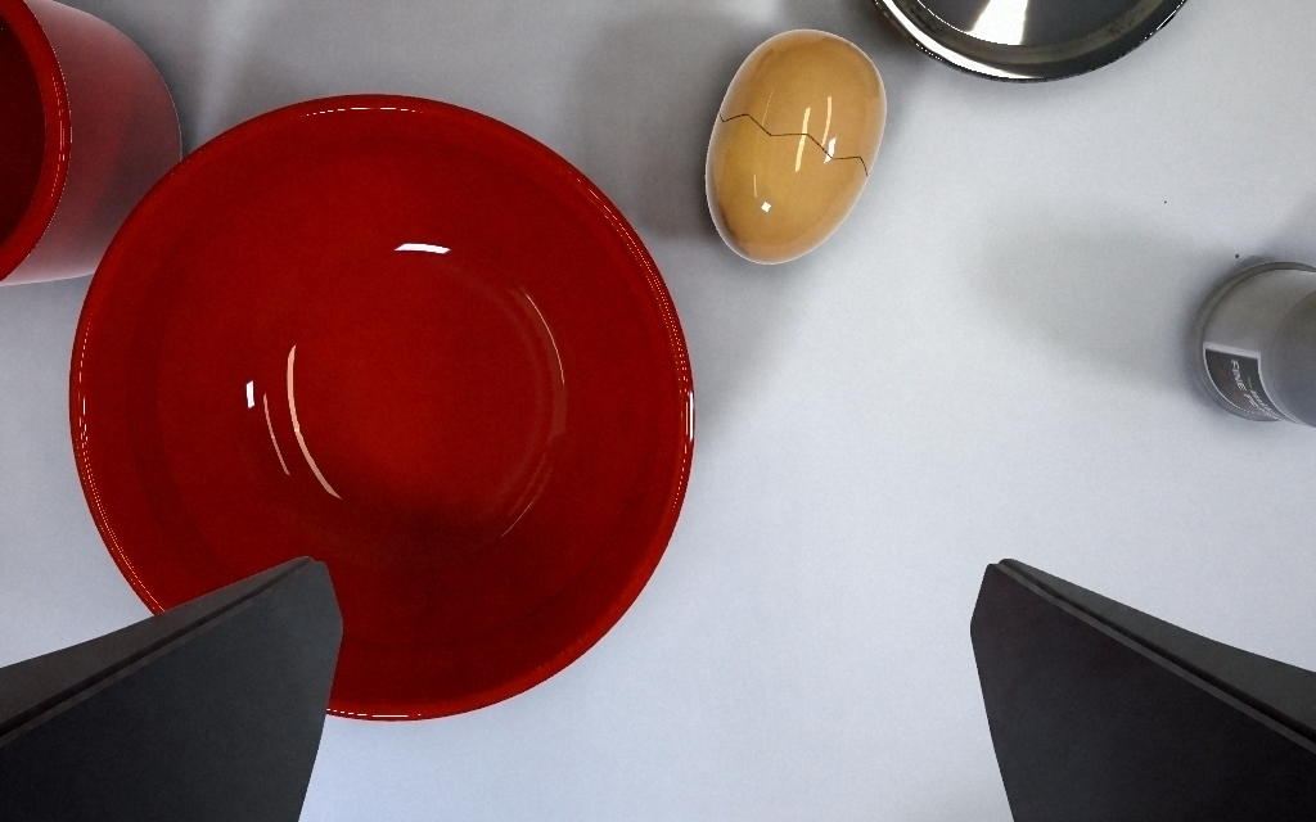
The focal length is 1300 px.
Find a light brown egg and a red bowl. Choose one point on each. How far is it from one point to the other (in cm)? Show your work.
Light brown egg: pixel (762, 186), depth: about 33.5 cm
Red bowl: pixel (391, 278), depth: about 38.3 cm
Gap across the image: about 10.7 cm
Depth gap = 38.3 - 33.5 = 4.8 cm
Straight-line distance = sqrt(gap across the image^2 + depth gap^2) = sqrt(10.7^2 + 4.8^2) = 11.7 cm
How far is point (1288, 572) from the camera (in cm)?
38.3
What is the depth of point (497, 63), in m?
0.377
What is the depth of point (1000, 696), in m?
0.125
